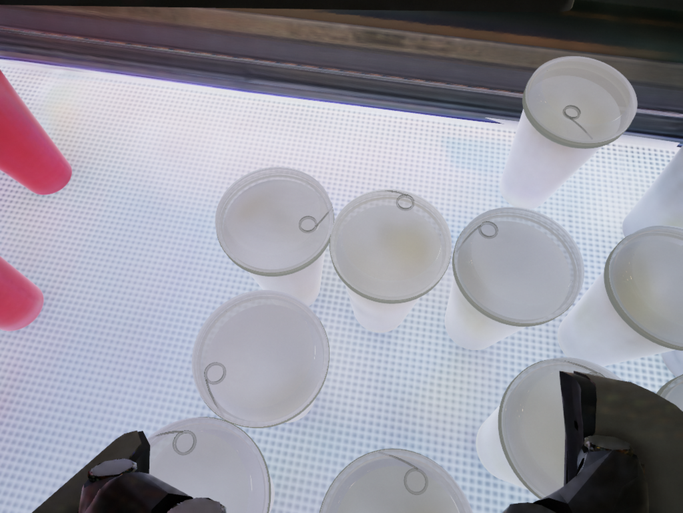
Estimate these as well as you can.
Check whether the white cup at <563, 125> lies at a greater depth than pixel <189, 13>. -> nope
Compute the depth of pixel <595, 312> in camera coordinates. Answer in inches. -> 14.2
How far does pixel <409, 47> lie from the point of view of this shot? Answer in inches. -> 20.1
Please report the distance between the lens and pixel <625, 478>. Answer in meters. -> 0.068
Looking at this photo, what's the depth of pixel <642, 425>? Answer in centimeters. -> 8.6
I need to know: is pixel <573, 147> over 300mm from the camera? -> yep
